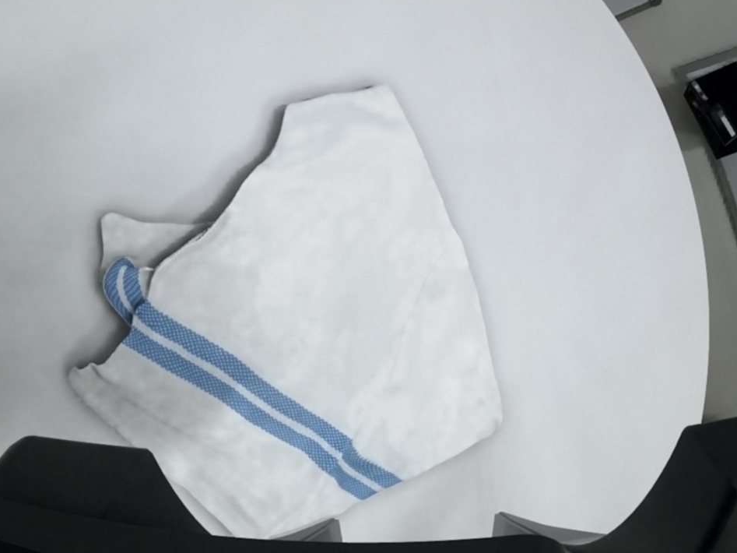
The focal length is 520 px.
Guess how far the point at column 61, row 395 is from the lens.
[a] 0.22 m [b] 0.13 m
[a]
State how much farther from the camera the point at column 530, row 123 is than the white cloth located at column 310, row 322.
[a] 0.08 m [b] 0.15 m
[b]
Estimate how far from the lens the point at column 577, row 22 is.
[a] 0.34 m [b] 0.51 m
[b]
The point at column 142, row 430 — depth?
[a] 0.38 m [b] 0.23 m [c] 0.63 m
[b]
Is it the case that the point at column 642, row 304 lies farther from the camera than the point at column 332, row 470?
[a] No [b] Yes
[b]
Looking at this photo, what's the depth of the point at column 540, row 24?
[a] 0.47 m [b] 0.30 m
[a]
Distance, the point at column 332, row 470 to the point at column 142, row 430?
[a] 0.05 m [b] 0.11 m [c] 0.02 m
[b]
